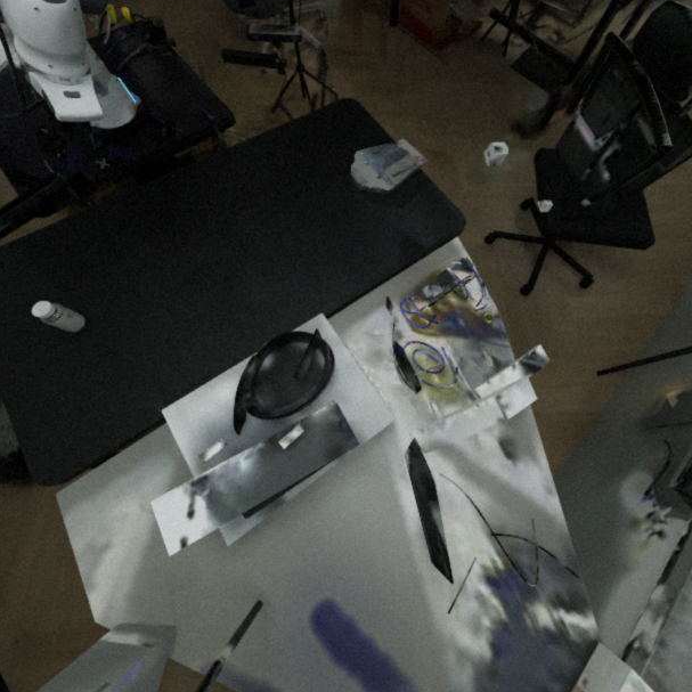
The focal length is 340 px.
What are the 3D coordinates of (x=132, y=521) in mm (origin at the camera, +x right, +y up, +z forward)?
(-464, -380, 877)

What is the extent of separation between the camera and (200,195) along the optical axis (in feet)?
3.54

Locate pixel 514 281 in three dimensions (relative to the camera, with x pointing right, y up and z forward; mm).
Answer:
(941, 368, 1767)

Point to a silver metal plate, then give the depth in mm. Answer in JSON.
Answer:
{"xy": [382, 162], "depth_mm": 1080}

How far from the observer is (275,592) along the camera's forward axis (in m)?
0.83

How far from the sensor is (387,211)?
1051 mm

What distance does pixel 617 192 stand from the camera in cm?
115.9

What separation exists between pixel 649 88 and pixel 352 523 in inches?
58.59

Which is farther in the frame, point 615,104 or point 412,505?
point 615,104

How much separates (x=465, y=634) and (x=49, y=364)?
1163 mm

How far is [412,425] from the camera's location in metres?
0.90

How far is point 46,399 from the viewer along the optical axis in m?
0.93

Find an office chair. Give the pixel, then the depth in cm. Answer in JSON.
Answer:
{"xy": [633, 138], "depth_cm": 104.4}

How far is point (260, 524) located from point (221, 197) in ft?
3.01

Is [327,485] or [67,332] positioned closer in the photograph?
[327,485]

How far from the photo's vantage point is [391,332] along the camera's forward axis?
97.0 cm

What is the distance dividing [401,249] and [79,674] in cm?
106.9

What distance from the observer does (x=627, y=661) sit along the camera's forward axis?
75.2cm

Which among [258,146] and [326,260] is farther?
[258,146]
